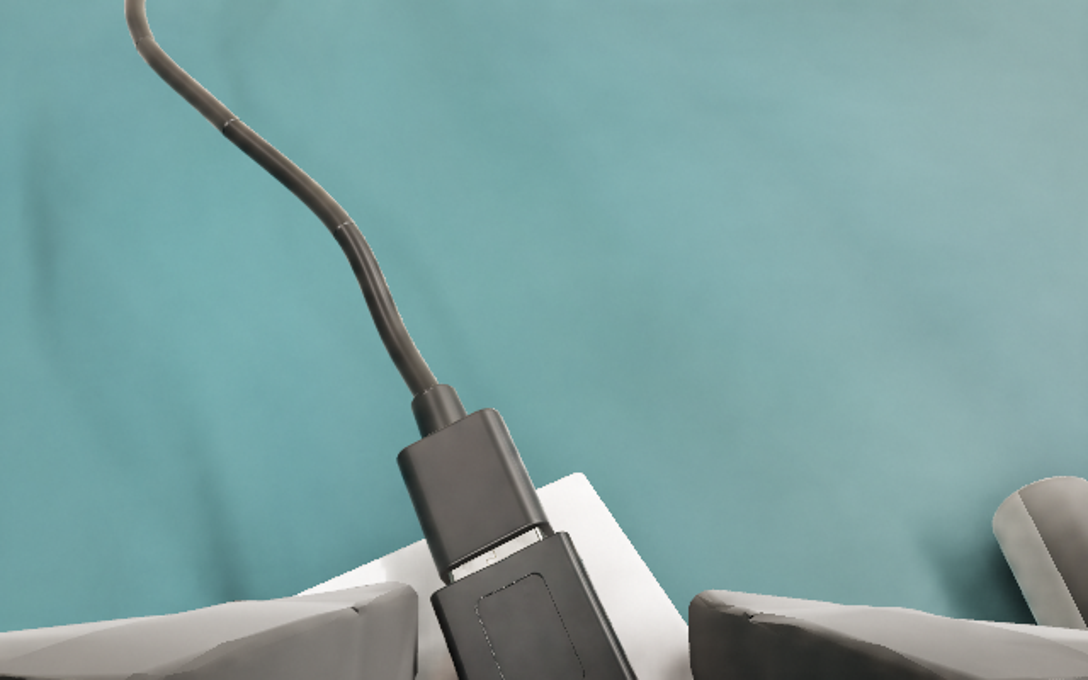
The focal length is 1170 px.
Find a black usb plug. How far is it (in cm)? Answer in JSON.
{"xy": [487, 488], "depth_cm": 13.6}
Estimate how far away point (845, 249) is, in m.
0.227
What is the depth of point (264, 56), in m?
0.288
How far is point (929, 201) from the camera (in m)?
0.235
